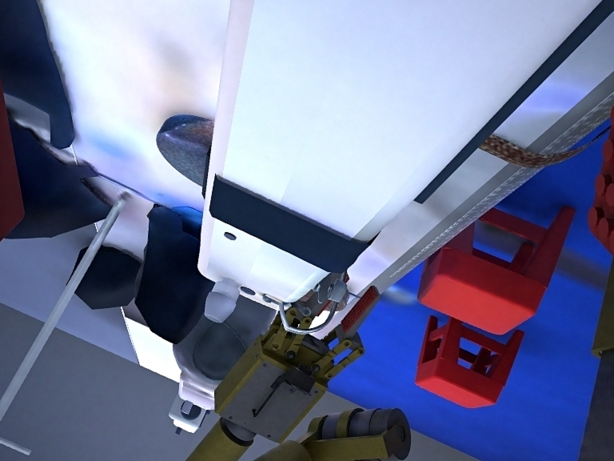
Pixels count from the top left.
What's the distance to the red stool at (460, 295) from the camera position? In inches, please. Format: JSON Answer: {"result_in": 76.4}
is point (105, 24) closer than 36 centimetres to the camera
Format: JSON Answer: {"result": false}
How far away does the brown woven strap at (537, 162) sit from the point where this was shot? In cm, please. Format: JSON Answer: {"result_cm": 59.1}
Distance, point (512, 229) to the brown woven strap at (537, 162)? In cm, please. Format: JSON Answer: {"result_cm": 139.7}
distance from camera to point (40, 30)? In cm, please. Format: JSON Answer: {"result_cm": 71.1}
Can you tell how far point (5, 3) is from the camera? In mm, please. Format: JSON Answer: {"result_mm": 670}
